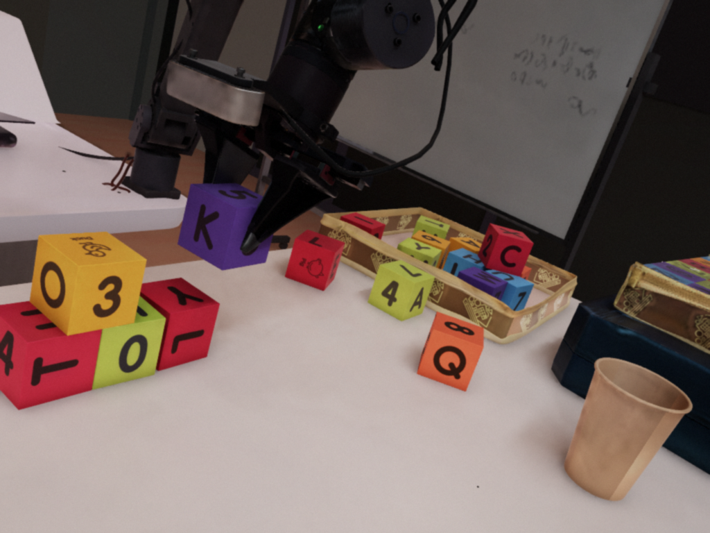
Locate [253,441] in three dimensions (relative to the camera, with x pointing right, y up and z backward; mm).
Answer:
(-72, -123, -442)

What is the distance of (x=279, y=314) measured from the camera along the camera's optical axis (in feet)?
2.112

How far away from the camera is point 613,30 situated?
170.1 cm

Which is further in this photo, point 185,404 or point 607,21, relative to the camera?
point 607,21

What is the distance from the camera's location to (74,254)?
0.404 m

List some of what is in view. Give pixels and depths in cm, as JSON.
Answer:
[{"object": "green letter block", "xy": [137, 345], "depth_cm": 45.6}, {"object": "orange block", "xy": [460, 346], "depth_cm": 59.3}, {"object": "purple block", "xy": [212, 212], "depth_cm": 46.4}, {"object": "yellow block", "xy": [96, 291], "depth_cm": 40.9}, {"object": "red letter block", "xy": [36, 352], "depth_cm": 39.5}, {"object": "paper cup", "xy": [610, 452], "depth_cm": 48.5}]

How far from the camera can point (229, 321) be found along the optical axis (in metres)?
0.599

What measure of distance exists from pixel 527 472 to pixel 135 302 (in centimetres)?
33.2

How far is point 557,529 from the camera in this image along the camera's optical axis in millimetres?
448

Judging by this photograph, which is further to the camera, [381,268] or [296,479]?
[381,268]

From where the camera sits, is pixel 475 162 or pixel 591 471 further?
pixel 475 162

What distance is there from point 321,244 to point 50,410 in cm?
37.9

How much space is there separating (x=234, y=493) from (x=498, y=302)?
43.5 centimetres

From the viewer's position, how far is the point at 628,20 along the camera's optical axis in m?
1.672

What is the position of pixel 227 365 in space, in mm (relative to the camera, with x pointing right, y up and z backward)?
(-107, -83, -525)

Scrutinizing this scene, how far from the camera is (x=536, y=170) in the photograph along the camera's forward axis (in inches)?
73.80

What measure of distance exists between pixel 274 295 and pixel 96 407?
27.9 cm

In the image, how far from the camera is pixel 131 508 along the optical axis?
0.355m
